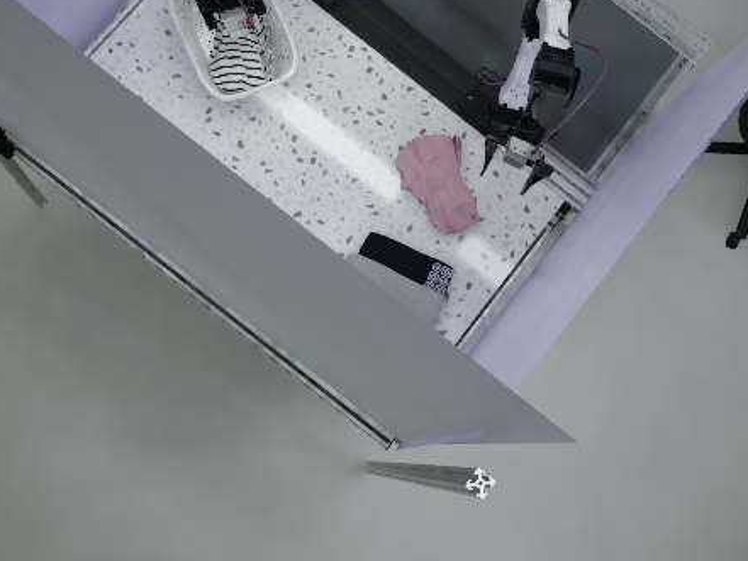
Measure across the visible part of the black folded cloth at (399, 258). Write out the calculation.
Actual span ≈ 22.0 cm
Edges: (364, 242), (449, 281)
Span in the image = √((449 - 364)² + (281 - 242)²) = 94 px
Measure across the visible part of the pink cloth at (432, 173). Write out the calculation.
Actual span ≈ 24.2 cm
Edges: (423, 135), (448, 233)
Span in the image = √((448 - 423)² + (233 - 135)²) = 101 px
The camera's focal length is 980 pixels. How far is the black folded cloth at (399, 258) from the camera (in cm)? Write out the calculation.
Distance = focal length × actual span / span in the image = 980 × 22.0 / 94 = 229.4 cm
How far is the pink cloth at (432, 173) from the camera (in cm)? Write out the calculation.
Distance = focal length × actual span / span in the image = 980 × 24.2 / 101 = 234.8 cm
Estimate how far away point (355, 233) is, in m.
2.329
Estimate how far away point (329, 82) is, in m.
2.403
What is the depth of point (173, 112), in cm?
234.0
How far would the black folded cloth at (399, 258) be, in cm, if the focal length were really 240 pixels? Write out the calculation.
Distance = focal length × actual span / span in the image = 240 × 22.0 / 94 = 56.2 cm
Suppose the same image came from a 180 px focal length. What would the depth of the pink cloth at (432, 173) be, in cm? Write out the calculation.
Distance = focal length × actual span / span in the image = 180 × 24.2 / 101 = 43.1 cm
